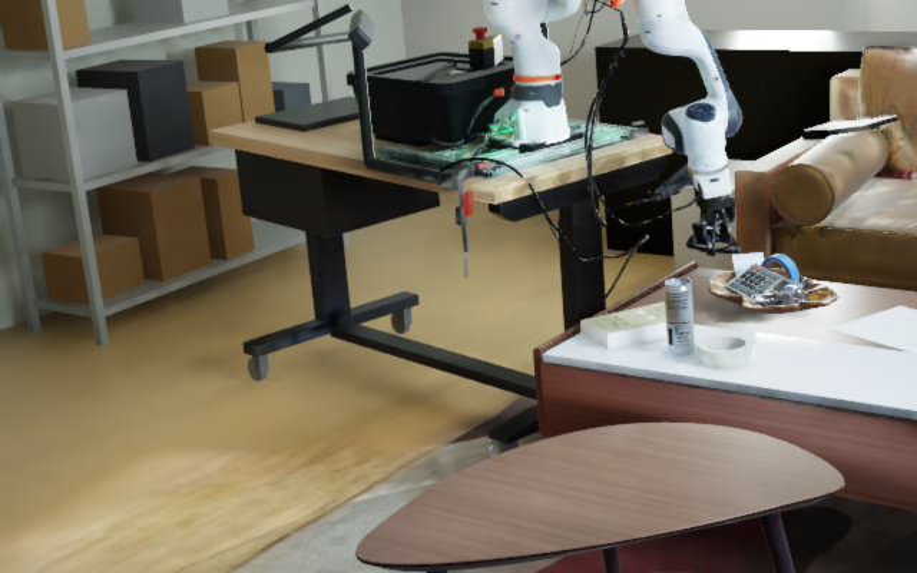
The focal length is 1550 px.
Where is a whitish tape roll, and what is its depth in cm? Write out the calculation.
Location: (714, 354)
Edge pixels: (698, 351), (755, 351)
Size in pixels = 755 - 698 = 57 px
True size ≈ 11.4 cm
Depth = focal length * true size / size in pixels = 1550 * 11.4 / 57 = 310.0 cm
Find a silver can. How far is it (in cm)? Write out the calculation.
Location: (684, 338)
Edge pixels: (677, 278), (681, 356)
Size in pixels = sqrt((681 - 677)^2 + (356 - 278)^2) = 78 px
True size ≈ 16.3 cm
Depth = focal length * true size / size in pixels = 1550 * 16.3 / 78 = 323.9 cm
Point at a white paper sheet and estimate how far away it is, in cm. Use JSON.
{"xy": [893, 331], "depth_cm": 328.2}
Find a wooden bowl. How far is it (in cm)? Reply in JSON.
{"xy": [817, 298], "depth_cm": 342.8}
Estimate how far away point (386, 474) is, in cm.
383.3
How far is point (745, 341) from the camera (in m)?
3.187
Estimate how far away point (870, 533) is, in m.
3.291
